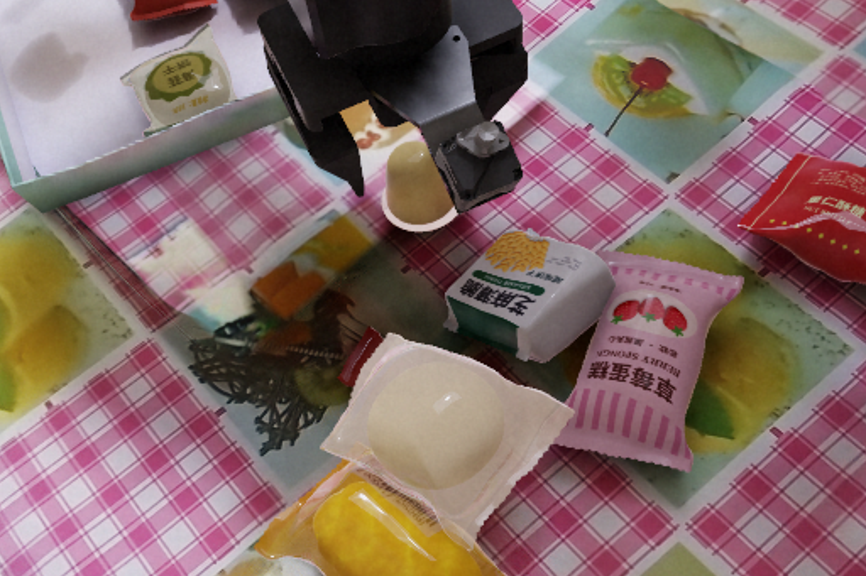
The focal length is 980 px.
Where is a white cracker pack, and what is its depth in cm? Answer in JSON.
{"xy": [542, 282], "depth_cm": 44.8}
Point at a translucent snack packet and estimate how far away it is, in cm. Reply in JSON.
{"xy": [443, 448], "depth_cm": 39.7}
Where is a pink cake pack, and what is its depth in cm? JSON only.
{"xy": [640, 421], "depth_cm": 42.7}
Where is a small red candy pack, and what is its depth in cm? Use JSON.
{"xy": [352, 372], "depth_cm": 47.5}
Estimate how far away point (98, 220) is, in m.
0.560
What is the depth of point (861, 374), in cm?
45.3
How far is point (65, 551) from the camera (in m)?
0.469
